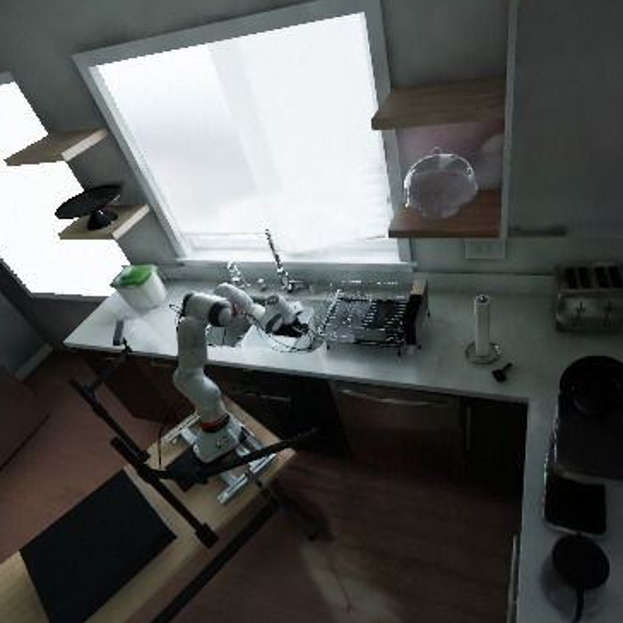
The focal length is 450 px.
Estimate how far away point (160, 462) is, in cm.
198.9
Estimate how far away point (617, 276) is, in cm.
183.0
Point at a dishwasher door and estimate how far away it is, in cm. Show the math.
Pixel: (411, 433)
Edges: (342, 423), (461, 438)
Apparent span = √((461 - 342)² + (438 - 423)²) = 120 px
True span ≈ 59.4 cm
Depth = focal length · true span / apparent span = 450 · 59.4 / 120 = 222.8 cm
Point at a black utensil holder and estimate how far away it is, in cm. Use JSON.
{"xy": [415, 308], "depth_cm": 207.9}
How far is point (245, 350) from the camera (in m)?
2.261
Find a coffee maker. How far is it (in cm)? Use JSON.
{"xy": [584, 440], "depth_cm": 118.1}
